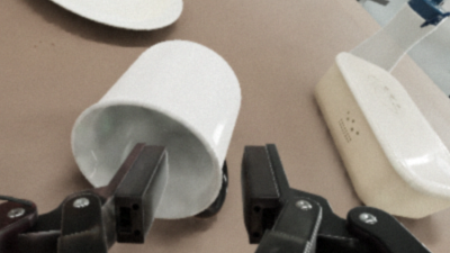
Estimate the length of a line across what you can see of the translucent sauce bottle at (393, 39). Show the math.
True span ≈ 5.1 cm
Edges: (382, 28), (405, 52)
Span in the image = √((405 − 382)² + (52 − 28)²) = 33 px
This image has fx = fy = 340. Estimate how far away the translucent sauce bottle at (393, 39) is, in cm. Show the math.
Distance from the camera = focal length × true span ÷ span in the image = 340 × 5.1 ÷ 33 = 52.5 cm
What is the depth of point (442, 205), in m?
0.348
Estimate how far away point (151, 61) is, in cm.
21.9
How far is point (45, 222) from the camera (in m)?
0.109
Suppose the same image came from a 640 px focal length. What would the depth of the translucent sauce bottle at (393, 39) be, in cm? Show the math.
Distance from the camera = focal length × true span ÷ span in the image = 640 × 5.1 ÷ 33 = 98.9 cm
